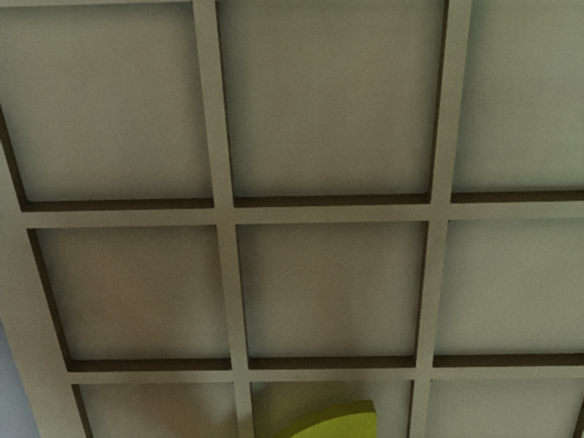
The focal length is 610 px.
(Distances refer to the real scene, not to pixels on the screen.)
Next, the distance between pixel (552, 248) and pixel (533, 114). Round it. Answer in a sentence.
The straight-line distance between pixel (552, 248) and pixel (533, 114) is 2 cm.
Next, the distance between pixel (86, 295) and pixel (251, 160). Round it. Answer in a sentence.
The straight-line distance between pixel (86, 295) and pixel (251, 160) is 3 cm.
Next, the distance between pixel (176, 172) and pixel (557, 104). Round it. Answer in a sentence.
The straight-line distance between pixel (176, 172) and pixel (557, 104) is 5 cm.
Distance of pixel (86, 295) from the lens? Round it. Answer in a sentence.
The estimated depth of pixel (86, 295) from the camera is 9 cm.
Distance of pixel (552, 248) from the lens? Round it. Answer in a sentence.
From the look of it, pixel (552, 248) is 9 cm from the camera.
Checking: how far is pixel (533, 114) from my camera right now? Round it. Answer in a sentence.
Relative to the camera, pixel (533, 114) sits at a depth of 8 cm.
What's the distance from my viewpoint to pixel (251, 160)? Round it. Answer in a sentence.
Pixel (251, 160) appears at a camera distance of 8 cm.
